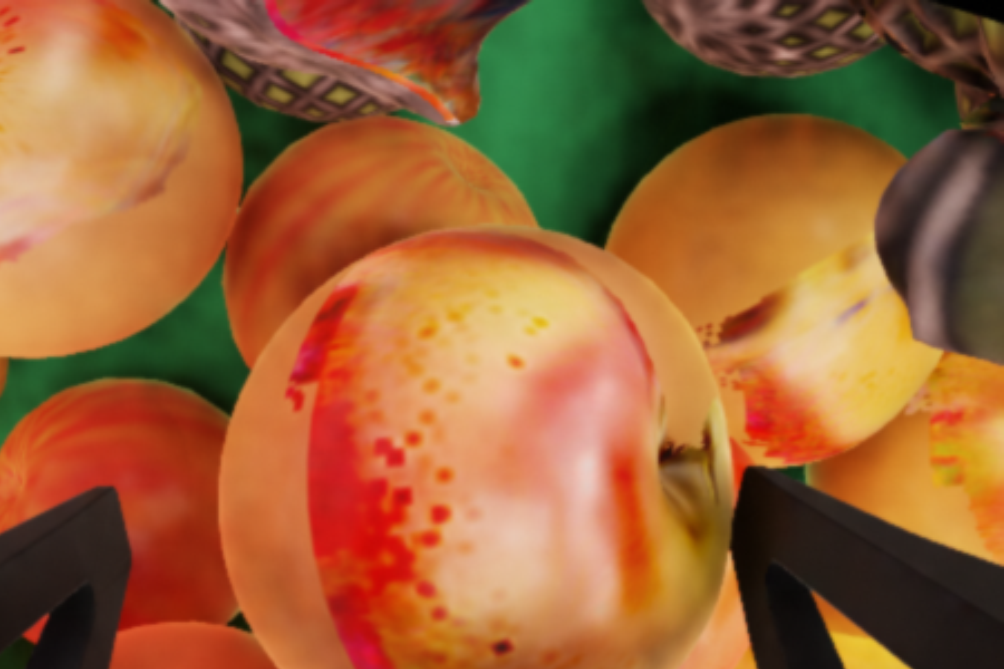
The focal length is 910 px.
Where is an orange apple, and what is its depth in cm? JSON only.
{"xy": [460, 424], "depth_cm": 10.5}
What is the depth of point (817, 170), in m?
0.177
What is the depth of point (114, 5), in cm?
16.4
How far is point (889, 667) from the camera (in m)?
0.213
